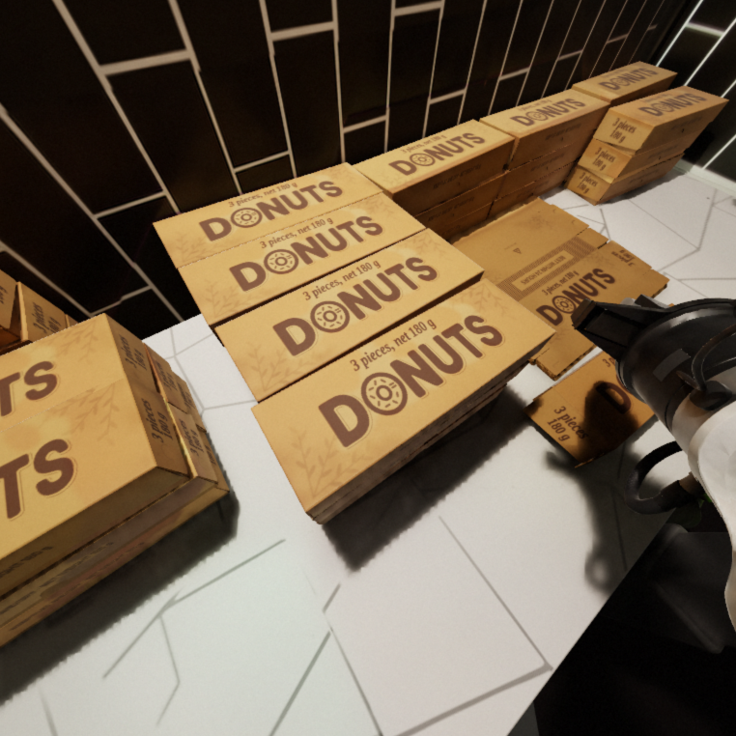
**Question:** From this vantage point, how far off is pixel (x=96, y=466)? Reply in plain English.
**Answer:** About 211 mm from the camera.

**Question:** From this vantage point, how far off is pixel (x=524, y=615)? Reply in plain English.
**Answer:** About 301 mm from the camera.

**Question:** From this vantage point, how far off is pixel (x=226, y=553)? Reply in plain English.
**Answer:** About 321 mm from the camera.

**Question:** From this vantage point, how far off is pixel (x=451, y=500)? Reply in plain English.
**Answer:** About 353 mm from the camera.

**Question:** From this vantage point, how far off is the brown box located at (x=580, y=186)? Reply in plain English.
**Answer:** About 670 mm from the camera.

**Question:** From this vantage point, how far off is pixel (x=660, y=150)? Reply in plain English.
**Answer:** About 614 mm from the camera.

